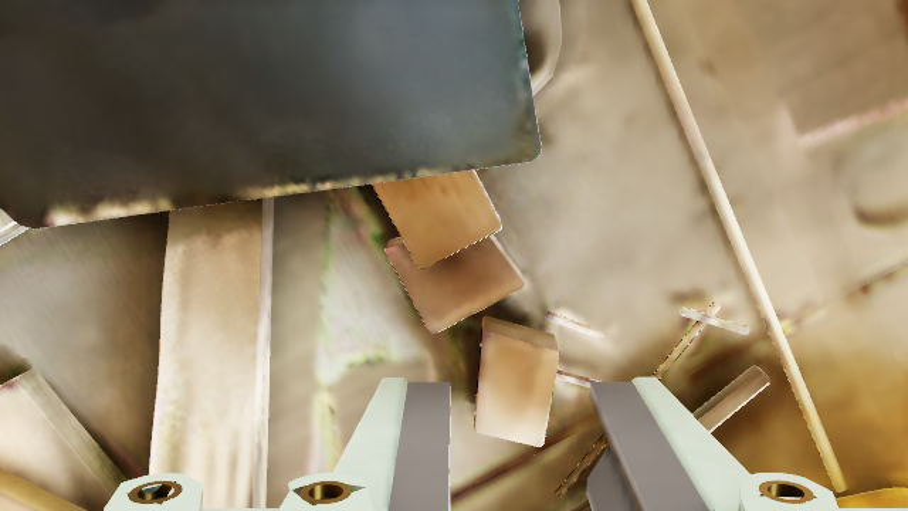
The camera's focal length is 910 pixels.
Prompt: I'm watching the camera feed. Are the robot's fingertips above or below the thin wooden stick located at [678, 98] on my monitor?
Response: below

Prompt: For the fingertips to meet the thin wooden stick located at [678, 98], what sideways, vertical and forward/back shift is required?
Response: right: 3.0 centimetres, up: 6.0 centimetres, forward: 1.9 centimetres

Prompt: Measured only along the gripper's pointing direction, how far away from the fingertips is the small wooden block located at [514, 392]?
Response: approx. 0.8 centimetres

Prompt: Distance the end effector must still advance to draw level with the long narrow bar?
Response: approx. 1.3 centimetres

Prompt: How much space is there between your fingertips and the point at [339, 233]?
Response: approx. 5.2 centimetres

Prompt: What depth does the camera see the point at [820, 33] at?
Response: approx. 16.8 centimetres

